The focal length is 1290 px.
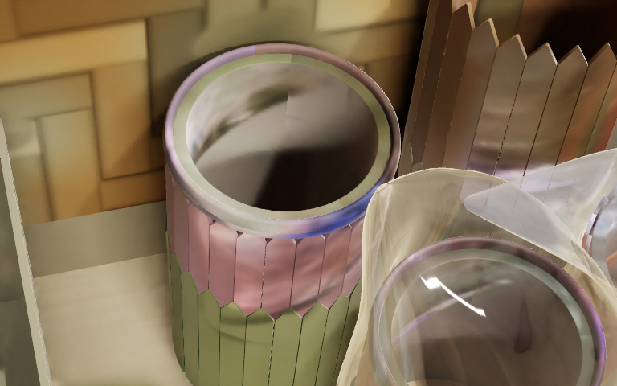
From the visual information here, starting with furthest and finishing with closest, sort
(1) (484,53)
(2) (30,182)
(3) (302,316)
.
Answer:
1. (2) (30,182)
2. (3) (302,316)
3. (1) (484,53)

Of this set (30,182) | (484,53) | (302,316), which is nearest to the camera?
(484,53)

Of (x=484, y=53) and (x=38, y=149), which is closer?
(x=484, y=53)

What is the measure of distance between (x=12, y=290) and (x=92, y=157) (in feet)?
0.323

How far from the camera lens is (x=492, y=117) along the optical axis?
50.7 cm

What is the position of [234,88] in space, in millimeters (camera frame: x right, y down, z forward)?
(-31, -44, 538)

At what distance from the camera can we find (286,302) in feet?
1.720

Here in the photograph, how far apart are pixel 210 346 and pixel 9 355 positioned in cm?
10.9

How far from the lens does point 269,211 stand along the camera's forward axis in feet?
1.598

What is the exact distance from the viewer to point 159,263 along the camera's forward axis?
65.8cm

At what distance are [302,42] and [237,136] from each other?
5.1 centimetres

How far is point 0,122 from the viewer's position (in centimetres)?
53.0

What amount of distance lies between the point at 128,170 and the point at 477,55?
178 mm

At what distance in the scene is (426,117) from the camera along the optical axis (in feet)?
1.780

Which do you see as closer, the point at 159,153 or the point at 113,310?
the point at 159,153

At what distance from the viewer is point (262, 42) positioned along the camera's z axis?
540 mm

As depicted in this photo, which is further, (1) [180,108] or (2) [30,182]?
(2) [30,182]

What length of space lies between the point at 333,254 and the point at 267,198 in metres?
0.108

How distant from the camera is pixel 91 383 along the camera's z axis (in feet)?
2.014

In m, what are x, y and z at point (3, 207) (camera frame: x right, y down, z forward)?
(-0.135, 0.006, 0.575)

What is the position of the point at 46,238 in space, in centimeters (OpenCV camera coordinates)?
(-12.6, 2.2, 62.5)

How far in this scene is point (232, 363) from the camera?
57.0cm

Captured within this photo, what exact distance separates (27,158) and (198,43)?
0.304 feet
